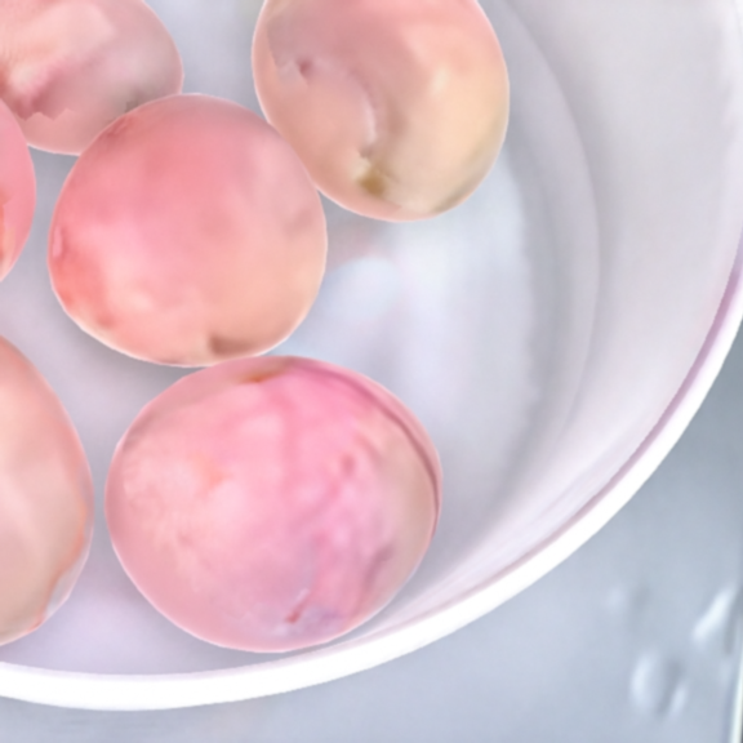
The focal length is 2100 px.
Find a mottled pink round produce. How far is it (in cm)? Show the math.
Location: (230, 551)
Edges: (144, 596), (403, 402)
Size in the image = √((403 − 144)² + (596 − 402)²) = 324 px
Physical size ≈ 5.1 cm
Distance from the camera = focal length × physical size / size in the image = 2100 × 5.1 / 324 = 33.1 cm
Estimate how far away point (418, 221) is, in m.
0.386
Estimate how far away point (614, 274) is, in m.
0.362
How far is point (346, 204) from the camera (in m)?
0.365
